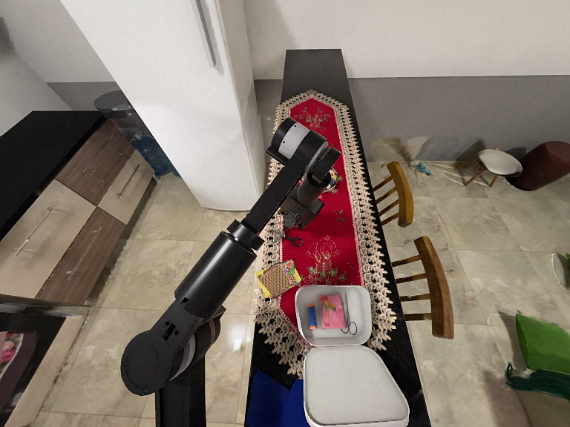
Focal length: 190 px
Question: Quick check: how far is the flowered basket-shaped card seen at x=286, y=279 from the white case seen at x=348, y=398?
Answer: 11.2 inches

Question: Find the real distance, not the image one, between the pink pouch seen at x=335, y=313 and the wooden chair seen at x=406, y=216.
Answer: 23.0 inches

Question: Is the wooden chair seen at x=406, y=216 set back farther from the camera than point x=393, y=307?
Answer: Yep

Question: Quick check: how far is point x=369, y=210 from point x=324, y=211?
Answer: 6.3 inches

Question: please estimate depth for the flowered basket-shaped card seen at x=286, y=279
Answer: 22.6 inches

